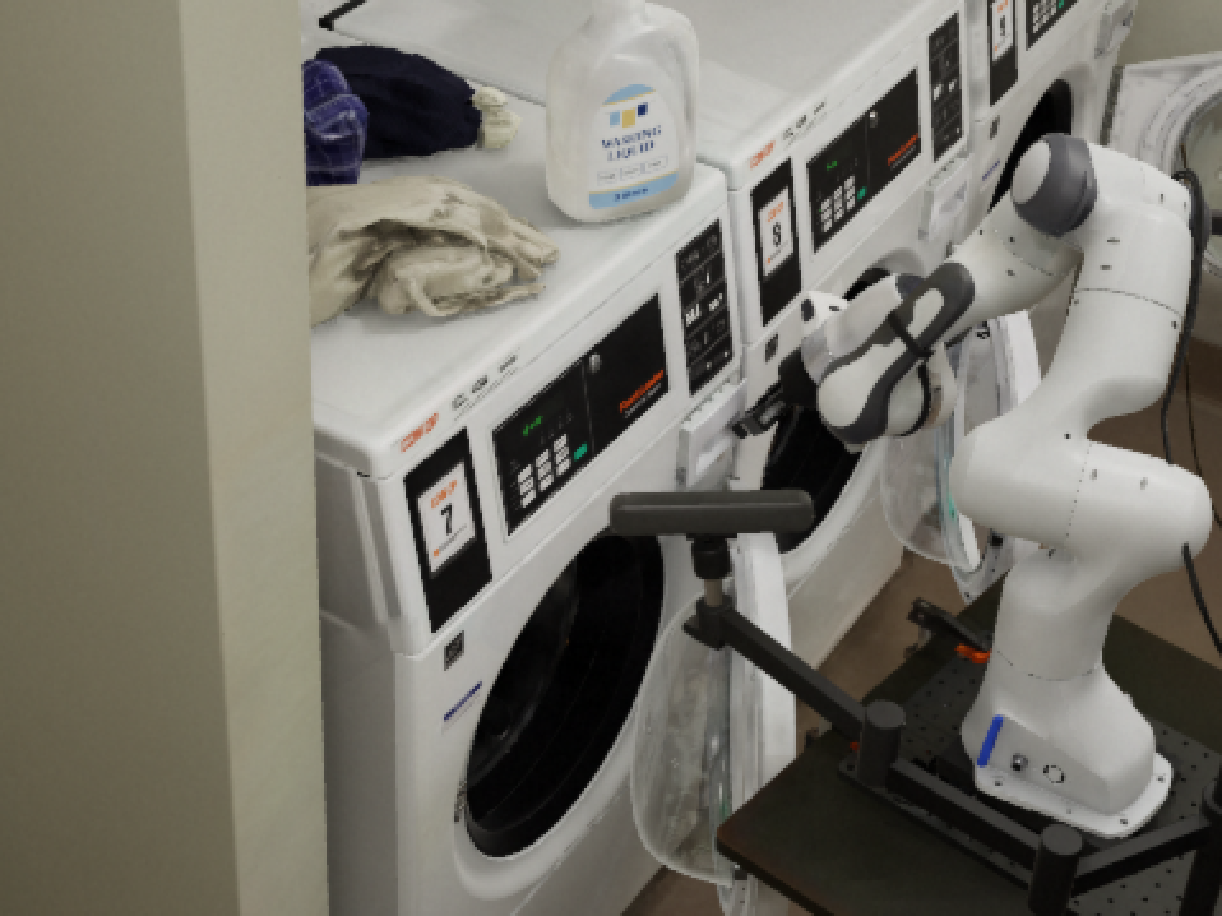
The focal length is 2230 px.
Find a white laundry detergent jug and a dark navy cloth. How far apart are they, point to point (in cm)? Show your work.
White laundry detergent jug: at (616, 172), depth ≈ 249.1 cm
Dark navy cloth: at (404, 110), depth ≈ 257.4 cm
Offset across the image ≈ 26.1 cm
Depth offset = 257.4 - 249.1 = 8.3 cm
Straight-line distance = sqrt(offset across the image^2 + depth offset^2) = sqrt(26.1^2 + 8.3^2) = 27.4 cm
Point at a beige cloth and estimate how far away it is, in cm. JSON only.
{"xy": [470, 241], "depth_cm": 238.2}
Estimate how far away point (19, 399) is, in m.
2.003
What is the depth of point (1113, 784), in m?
2.255
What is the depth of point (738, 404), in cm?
277.0
